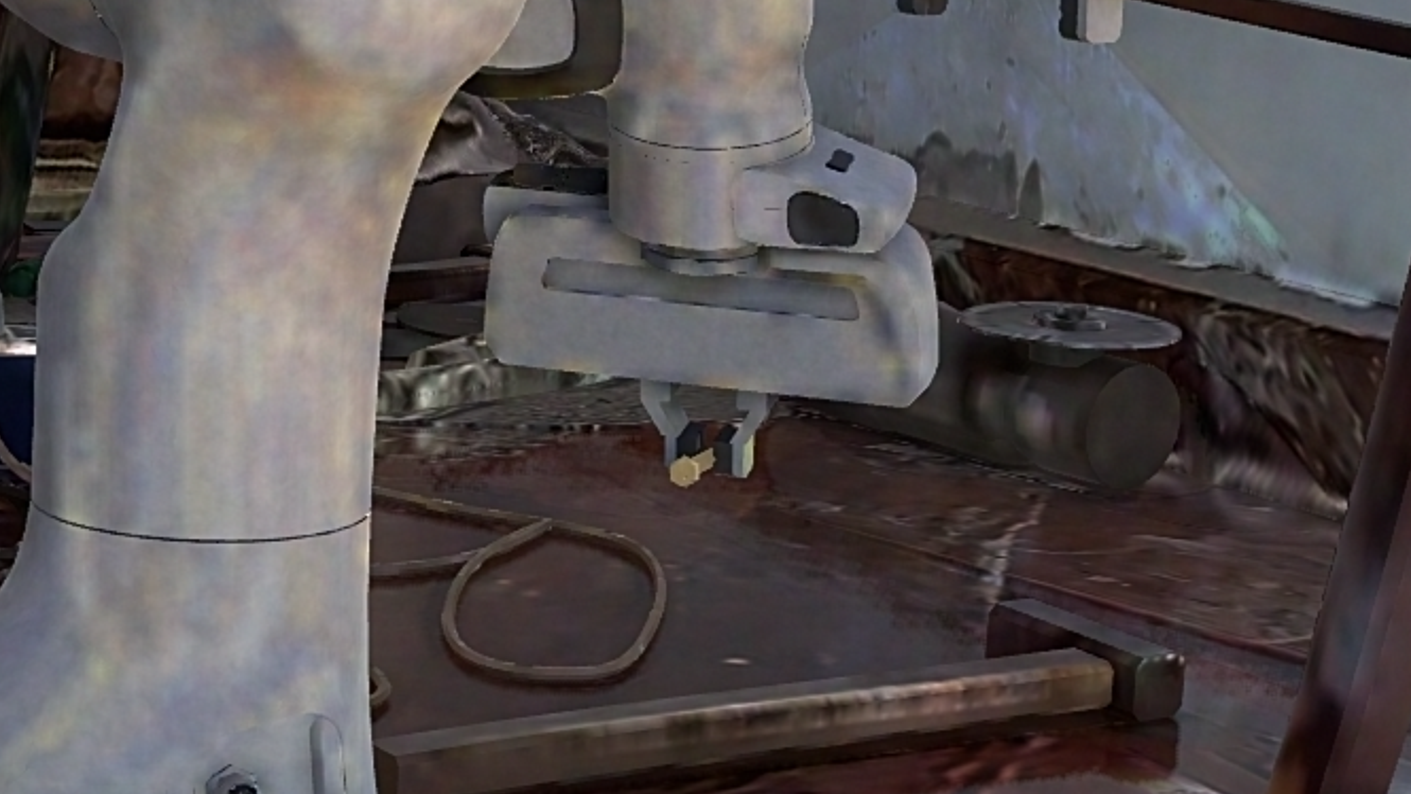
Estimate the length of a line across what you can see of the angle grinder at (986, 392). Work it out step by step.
Physical size ≈ 8.5 cm
Edge pixels: (972, 453), (1008, 301)
Size in pixels = √((1008 − 972)² + (453 − 301)²) = 156 px
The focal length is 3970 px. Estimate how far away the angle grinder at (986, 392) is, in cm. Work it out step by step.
Distance from the camera = focal length × physical size / size in pixels = 3970 × 8.5 / 156 = 216.3 cm
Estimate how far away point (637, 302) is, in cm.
174.0
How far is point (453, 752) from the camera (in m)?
1.475
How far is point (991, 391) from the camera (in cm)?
212.2
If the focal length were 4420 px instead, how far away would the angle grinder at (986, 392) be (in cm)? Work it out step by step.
Distance from the camera = focal length × physical size / size in pixels = 4420 × 8.5 / 156 = 240.8 cm
